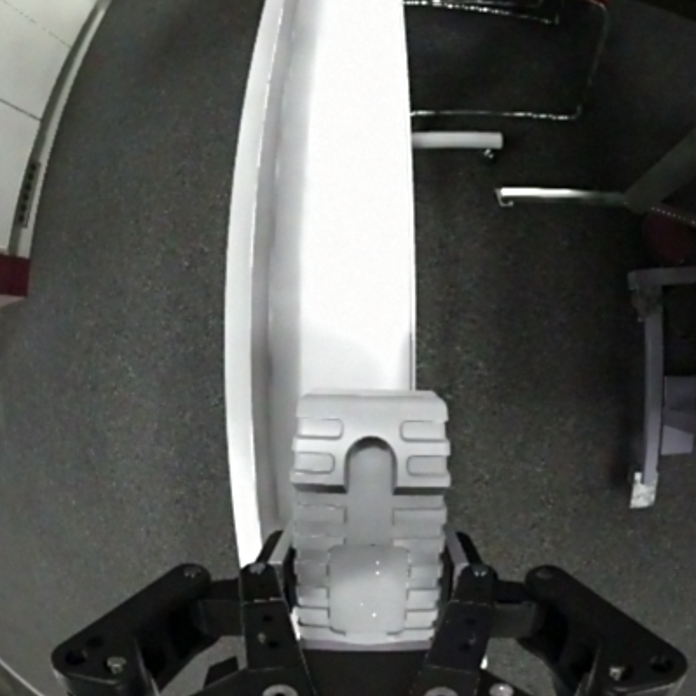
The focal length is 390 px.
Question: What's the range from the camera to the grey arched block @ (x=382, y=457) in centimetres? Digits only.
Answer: 12.8

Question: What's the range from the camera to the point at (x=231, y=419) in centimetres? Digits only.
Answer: 20.5

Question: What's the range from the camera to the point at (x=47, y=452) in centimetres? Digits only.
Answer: 118.0

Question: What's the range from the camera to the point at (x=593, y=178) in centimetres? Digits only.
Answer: 78.5

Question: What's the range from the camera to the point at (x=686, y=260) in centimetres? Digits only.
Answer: 72.0

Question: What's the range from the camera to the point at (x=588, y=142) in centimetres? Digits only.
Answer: 78.7

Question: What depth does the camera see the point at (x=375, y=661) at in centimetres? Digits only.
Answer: 6.3

